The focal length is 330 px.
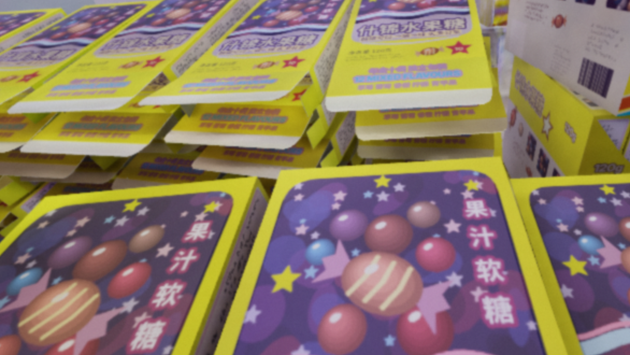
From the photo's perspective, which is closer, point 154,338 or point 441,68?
point 154,338

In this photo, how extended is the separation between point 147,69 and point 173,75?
16 millimetres

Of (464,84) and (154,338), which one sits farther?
(464,84)

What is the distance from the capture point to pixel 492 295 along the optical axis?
87 millimetres

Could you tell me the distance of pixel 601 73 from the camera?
179 millimetres

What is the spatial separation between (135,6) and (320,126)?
26.4 centimetres

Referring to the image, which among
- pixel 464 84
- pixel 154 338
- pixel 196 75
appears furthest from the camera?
pixel 196 75

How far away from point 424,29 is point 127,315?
0.220m

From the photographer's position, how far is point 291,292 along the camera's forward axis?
0.360 feet

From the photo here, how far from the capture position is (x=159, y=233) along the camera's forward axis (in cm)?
14.5

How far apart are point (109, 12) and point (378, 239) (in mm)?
398

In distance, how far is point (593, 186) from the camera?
13.3 cm

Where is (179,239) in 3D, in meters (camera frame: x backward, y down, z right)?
(-0.140, 0.023, -0.045)

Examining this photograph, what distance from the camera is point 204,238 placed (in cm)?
13.7

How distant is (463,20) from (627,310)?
0.198m

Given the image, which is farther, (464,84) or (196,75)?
(196,75)

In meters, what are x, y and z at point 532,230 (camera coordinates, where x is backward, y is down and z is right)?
(-0.128, 0.025, 0.101)

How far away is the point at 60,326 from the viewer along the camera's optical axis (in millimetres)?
127

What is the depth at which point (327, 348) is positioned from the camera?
0.308 ft

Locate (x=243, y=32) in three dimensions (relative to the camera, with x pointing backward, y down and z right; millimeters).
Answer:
(-290, -119, -49)

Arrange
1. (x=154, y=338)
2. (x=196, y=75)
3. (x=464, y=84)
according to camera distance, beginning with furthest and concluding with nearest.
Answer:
(x=196, y=75), (x=464, y=84), (x=154, y=338)

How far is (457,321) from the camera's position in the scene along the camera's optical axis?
8.6cm

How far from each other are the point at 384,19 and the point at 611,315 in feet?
0.750
